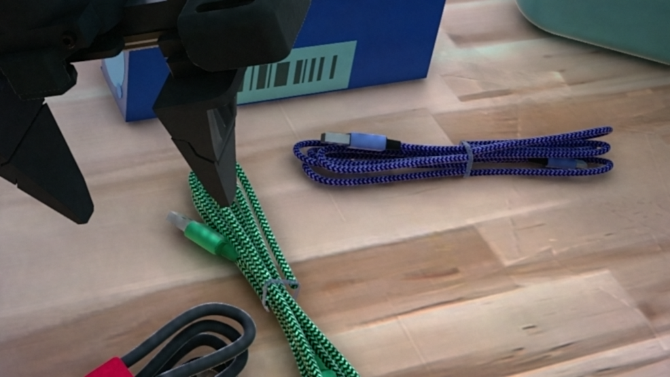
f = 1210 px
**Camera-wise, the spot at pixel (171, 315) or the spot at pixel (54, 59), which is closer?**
The closer one is the spot at pixel (54, 59).

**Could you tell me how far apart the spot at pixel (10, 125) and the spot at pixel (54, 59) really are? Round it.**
Roughly 0.06 m.

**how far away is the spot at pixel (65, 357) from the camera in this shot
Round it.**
0.49 m, roughly.

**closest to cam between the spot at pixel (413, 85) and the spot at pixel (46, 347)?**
Going with the spot at pixel (46, 347).

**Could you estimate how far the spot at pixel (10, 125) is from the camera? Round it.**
Maybe 0.46 m.

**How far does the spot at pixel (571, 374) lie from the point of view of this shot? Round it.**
The depth is 0.52 m.

